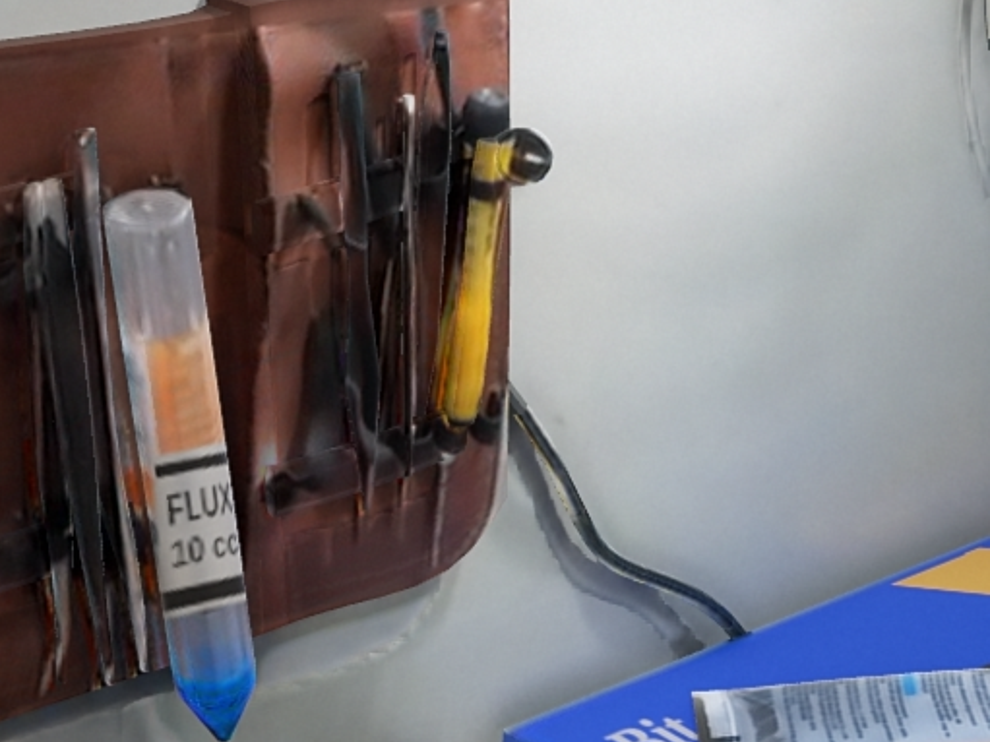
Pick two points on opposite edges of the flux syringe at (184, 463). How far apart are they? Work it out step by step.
Real span ≈ 1.8 cm
Edge pixels: (141, 470), (226, 458)
Apparent span = sqrt((226 - 141)^2 + (470 - 458)^2) = 86 px
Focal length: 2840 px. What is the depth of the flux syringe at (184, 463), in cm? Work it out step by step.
Depth = focal length * real span / apparent span = 2840 * 1.8 / 86 = 59.4 cm
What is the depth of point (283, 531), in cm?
64.5
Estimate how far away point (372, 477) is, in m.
0.645
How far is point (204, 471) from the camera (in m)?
0.597
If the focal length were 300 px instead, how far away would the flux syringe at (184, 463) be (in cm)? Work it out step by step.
Depth = focal length * real span / apparent span = 300 * 1.8 / 86 = 6.3 cm
